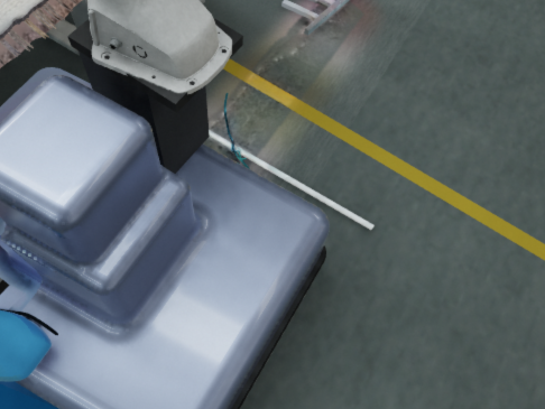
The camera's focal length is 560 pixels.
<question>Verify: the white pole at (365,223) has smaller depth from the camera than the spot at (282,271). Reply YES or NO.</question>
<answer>NO.</answer>
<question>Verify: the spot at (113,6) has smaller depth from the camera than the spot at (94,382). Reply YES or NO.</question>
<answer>YES.</answer>
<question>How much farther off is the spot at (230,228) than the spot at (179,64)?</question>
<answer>31.7 cm.</answer>
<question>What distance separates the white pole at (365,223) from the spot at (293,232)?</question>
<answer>44.9 cm.</answer>
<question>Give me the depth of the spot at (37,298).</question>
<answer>107.1 cm.</answer>
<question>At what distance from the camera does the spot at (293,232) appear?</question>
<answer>115.8 cm.</answer>
